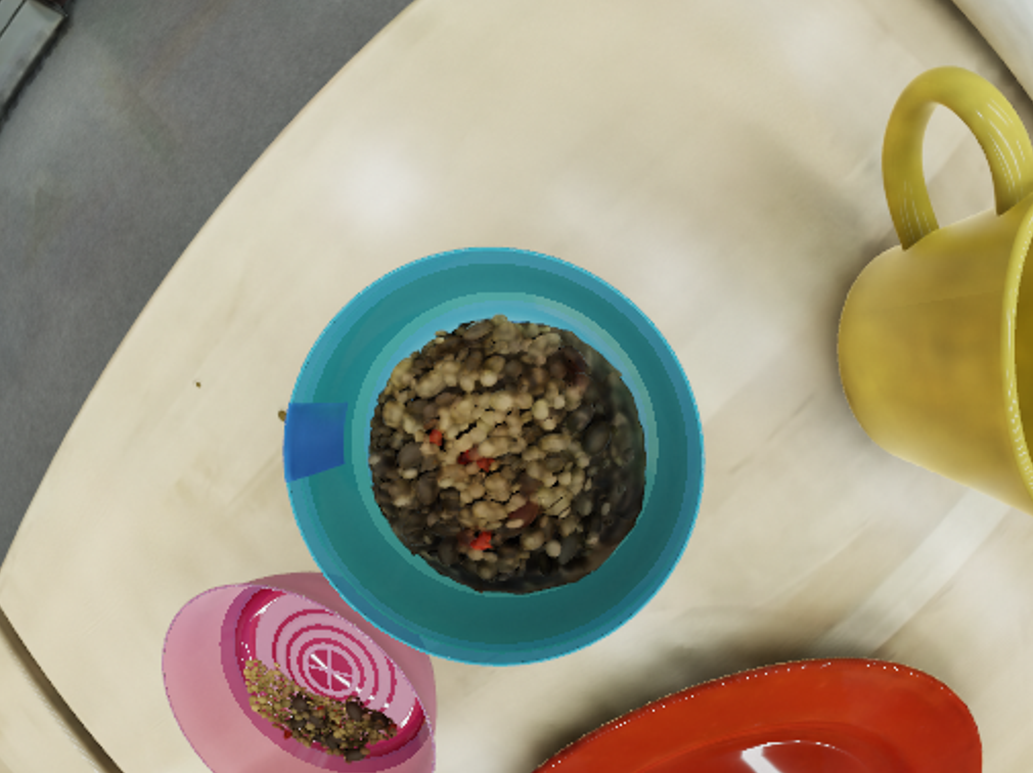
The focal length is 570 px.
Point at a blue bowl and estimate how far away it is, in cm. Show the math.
Position in the image: (424, 309)
Edge pixels: (282, 457), (705, 457)
Span in the image = 705 − 282 = 423 px
Physical span ≈ 12.2 cm
Distance = focal length × physical span / span in the image = 570 × 12.2 / 423 = 16.4 cm
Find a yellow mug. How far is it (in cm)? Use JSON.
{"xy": [1027, 358], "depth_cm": 12.4}
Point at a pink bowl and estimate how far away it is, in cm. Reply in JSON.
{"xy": [230, 726], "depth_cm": 22.4}
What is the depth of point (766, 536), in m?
0.185
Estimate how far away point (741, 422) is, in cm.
18.3
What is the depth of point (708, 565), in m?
0.191
